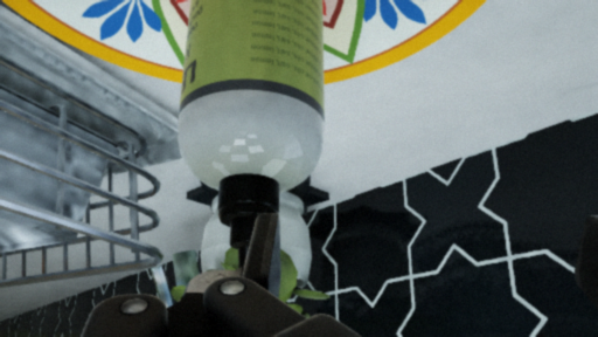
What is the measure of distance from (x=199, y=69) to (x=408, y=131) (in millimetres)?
285

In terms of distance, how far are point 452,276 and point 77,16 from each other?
385mm

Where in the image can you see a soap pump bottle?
[276,121]

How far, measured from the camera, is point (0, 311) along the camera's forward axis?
1.522 m

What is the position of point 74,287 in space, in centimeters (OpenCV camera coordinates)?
(-48.5, 25.6, 117.9)

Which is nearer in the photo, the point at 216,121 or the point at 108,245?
the point at 216,121

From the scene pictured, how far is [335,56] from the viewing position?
35.0cm

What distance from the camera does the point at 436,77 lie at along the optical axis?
0.405 m

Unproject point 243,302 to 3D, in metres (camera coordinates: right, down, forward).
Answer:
(-0.011, 0.026, 0.105)

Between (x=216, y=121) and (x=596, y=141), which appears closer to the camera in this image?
(x=216, y=121)

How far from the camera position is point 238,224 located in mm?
231

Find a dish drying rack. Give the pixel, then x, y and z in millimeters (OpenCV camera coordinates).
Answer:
(105, 109), at (-156, -48, 441)

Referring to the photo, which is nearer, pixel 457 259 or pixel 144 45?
pixel 144 45

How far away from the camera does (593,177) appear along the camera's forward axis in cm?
43.6

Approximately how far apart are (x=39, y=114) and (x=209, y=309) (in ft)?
1.131

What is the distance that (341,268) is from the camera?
0.626 m

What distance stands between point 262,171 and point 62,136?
19.6 centimetres

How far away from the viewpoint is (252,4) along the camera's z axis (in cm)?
24.4

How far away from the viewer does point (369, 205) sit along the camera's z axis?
618 mm
